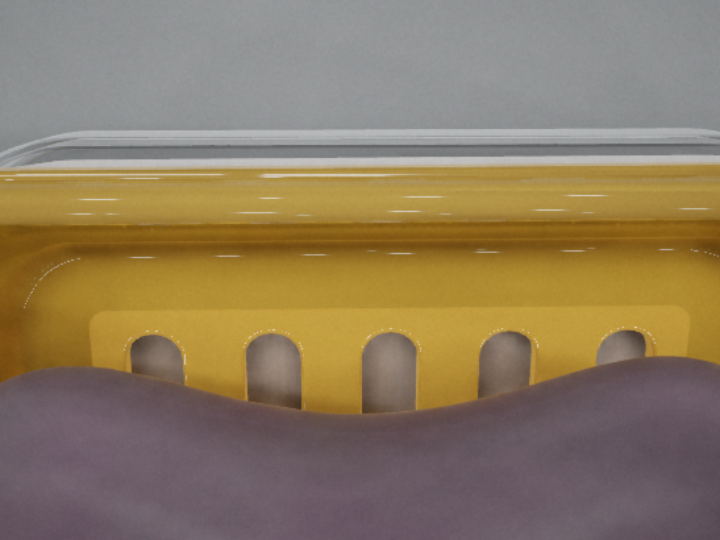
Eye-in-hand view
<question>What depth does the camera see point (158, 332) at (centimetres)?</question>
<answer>~12.3 centimetres</answer>
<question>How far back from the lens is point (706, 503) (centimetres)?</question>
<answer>~8.0 centimetres</answer>
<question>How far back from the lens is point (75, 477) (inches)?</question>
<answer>~3.1 inches</answer>
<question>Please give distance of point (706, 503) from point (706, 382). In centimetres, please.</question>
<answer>~1.2 centimetres</answer>
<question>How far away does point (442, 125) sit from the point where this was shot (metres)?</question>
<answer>~0.144 metres</answer>
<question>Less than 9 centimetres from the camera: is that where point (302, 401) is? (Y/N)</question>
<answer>N</answer>
